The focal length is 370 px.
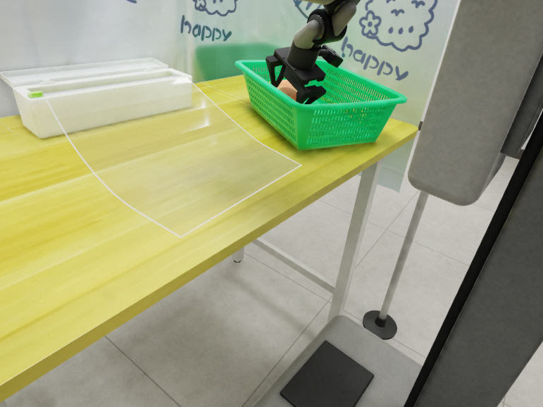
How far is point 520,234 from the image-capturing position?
45.5cm

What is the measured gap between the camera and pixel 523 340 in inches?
19.86

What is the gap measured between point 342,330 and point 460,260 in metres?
0.90

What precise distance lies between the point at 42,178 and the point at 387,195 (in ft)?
6.05

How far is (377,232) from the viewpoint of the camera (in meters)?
1.79

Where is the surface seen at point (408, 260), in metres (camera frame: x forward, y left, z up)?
(1.632, -0.609, -0.251)

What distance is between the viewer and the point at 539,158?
412mm

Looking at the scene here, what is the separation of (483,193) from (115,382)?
7.061ft

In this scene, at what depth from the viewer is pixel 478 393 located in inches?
22.99

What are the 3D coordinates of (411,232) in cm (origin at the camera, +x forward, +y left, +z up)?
(108.4, -41.4, -8.2)

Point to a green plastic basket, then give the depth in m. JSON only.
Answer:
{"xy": [290, 122], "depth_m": 0.718}

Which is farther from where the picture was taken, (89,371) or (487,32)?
(89,371)

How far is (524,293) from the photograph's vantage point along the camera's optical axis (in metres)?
0.48

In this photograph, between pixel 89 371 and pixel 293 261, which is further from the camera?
pixel 293 261

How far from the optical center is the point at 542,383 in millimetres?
1184

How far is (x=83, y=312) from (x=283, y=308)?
1043 mm

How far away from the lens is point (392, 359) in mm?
991

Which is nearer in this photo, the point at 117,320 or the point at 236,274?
the point at 117,320
